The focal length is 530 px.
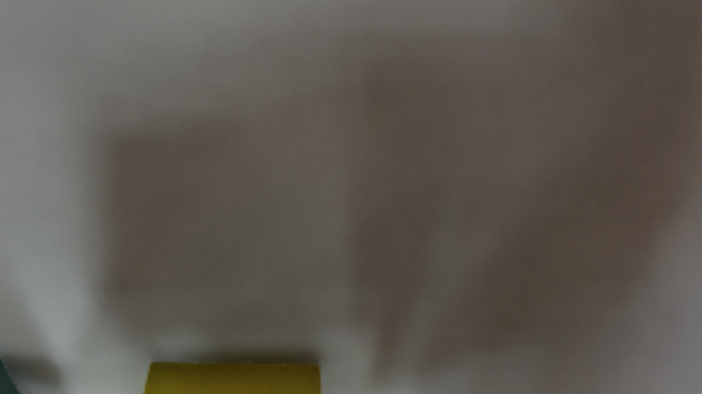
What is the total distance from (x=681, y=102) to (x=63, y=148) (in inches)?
2.66

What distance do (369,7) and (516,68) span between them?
0.017 m

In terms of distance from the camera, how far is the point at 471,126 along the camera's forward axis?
0.060m

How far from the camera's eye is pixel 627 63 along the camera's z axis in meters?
0.057

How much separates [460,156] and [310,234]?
21 millimetres

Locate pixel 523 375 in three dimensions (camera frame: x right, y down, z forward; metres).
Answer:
(0.029, 0.031, 0.096)

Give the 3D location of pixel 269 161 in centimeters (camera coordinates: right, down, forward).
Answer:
(-1.0, -0.4, 6.1)

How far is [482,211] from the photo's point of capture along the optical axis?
0.069 meters

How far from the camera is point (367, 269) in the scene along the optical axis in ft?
0.245

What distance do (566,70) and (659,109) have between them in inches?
0.48

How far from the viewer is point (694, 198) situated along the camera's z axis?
71 mm

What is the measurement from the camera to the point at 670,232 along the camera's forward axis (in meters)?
0.075

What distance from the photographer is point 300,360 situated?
3.50 inches

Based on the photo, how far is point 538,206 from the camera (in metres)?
0.069

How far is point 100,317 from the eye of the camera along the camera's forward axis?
0.077m

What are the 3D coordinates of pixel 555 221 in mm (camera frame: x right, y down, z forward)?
(25, 3, 71)
